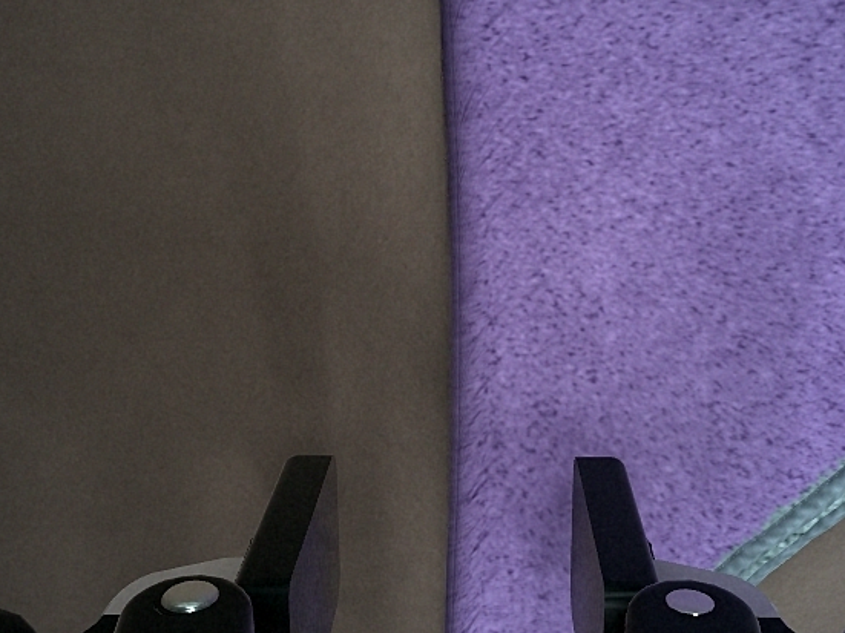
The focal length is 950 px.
Input: Gripper needs to go left or right to reach the spot at pixel <180, 9>? Answer in a sentence.
Output: Relative to my fingers, the spot at pixel <180, 9> is on my left.
Input: Which vertical way does the arm shift, in its camera's picture, to aim straight at the spot at pixel <784, 607>? Answer in a sentence.
Output: To line up on the spot at pixel <784, 607>, the camera view shows the gripper should go down.
Input: Does the hand have to go higher or lower in its camera image to point at the spot at pixel <180, 9>? Answer in a sentence.
Output: To be aimed dead at the spot at pixel <180, 9>, I should move in my camera view up.
Input: For alignment with the spot at pixel <784, 607>, would you move the gripper left or right? Answer in a sentence.
Output: The spot at pixel <784, 607> is positioned to the gripper's right.
